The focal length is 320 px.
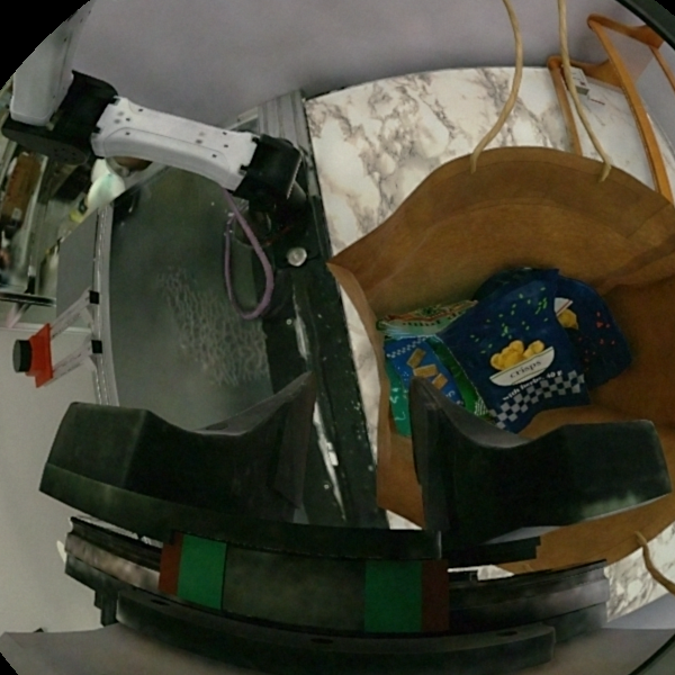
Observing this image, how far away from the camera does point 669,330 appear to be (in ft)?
0.461

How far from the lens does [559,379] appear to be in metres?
0.278

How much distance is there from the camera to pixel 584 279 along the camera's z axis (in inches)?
9.16

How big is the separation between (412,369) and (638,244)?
26.8cm

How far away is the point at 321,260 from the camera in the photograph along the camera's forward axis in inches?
18.09

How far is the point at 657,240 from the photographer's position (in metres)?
0.120

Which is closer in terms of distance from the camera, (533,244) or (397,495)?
(397,495)

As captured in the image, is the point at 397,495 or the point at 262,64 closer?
the point at 397,495

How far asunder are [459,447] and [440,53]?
705 millimetres

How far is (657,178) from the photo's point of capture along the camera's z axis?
0.203m

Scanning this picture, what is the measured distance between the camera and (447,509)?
3.03 inches

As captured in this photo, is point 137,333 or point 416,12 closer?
point 416,12

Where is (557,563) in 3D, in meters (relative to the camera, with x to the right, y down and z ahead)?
(0.113, 0.116, 0.109)

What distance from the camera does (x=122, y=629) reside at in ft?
0.059

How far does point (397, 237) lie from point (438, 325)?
0.394 feet

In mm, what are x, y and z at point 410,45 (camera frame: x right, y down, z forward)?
(112, -553, 419)

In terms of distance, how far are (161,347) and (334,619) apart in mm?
605
